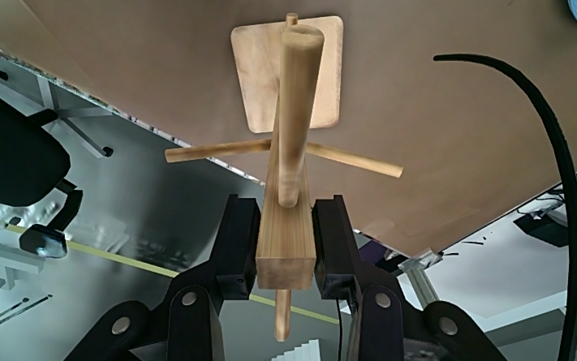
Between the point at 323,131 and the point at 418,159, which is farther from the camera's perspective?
the point at 418,159

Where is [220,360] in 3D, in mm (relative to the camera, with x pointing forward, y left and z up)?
(70, 22, -58)

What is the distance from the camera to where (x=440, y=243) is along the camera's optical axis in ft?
2.135

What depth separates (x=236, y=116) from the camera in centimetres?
41.9

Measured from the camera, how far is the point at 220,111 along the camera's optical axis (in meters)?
0.413

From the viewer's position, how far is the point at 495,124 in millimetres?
434

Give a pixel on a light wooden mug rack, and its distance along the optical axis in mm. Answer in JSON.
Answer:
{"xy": [277, 83], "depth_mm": 359}

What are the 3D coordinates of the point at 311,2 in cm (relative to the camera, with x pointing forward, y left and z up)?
(32.2, -3.2, 25.3)

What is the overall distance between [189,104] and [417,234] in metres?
0.650

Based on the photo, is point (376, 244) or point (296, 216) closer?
point (296, 216)

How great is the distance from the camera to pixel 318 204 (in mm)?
115

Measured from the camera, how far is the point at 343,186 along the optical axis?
522mm

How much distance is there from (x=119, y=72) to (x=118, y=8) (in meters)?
0.092

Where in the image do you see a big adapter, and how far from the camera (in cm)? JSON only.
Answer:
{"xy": [555, 232], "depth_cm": 57.2}

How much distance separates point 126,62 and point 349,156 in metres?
0.403

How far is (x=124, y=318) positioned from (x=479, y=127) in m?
0.578

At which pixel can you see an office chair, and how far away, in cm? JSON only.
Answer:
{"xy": [31, 174], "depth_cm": 83.3}

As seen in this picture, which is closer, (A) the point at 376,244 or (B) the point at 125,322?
(B) the point at 125,322

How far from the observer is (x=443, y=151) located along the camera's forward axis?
0.468 meters

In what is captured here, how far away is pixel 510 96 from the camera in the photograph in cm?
40.4
